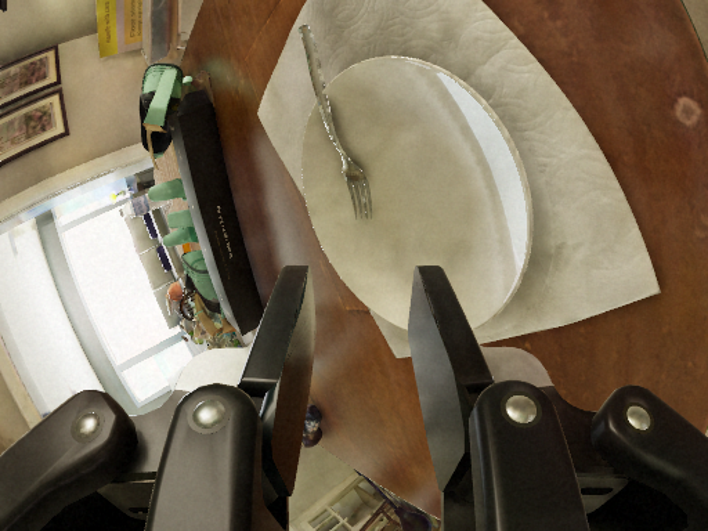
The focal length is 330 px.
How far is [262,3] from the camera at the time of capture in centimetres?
28.7

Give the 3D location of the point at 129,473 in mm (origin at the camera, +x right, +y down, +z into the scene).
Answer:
(-29, 27, 30)

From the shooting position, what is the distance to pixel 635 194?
0.436ft

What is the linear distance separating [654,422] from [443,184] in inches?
8.37

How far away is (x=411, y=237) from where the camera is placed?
26.9 cm

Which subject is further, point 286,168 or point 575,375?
point 286,168

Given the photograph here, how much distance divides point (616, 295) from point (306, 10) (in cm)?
34.6

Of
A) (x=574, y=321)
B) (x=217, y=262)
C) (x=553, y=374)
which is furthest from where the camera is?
(x=217, y=262)

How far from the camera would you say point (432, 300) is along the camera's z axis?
0.201 ft

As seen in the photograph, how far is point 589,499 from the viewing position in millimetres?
32

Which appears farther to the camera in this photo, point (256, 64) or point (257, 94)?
point (257, 94)

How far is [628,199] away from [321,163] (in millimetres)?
249

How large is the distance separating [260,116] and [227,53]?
0.133 m

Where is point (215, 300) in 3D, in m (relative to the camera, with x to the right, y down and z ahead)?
(-0.305, 0.078, 0.679)

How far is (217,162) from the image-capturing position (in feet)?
1.684

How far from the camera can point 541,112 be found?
15.6 centimetres

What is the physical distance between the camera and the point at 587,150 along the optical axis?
14.5 cm
